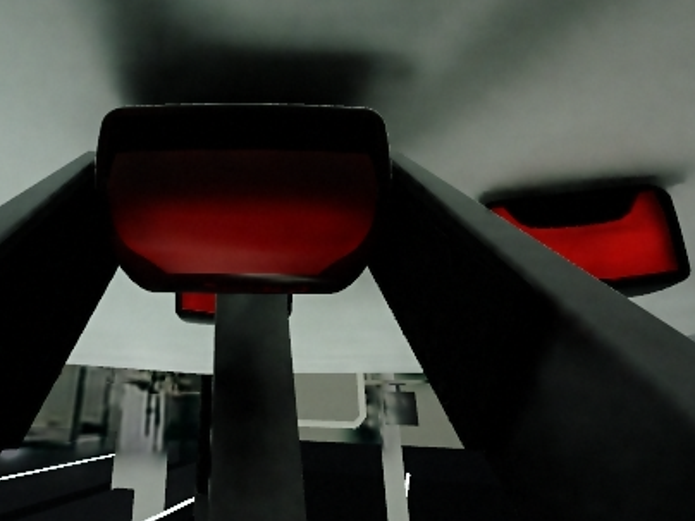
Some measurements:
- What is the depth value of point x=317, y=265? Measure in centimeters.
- about 8 cm
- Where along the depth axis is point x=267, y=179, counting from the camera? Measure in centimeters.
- about 7 cm
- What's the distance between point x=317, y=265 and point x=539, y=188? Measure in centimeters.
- about 10 cm
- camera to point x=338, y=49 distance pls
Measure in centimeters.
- about 8 cm
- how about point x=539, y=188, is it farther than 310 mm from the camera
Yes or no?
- no
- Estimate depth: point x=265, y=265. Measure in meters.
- about 0.07 m
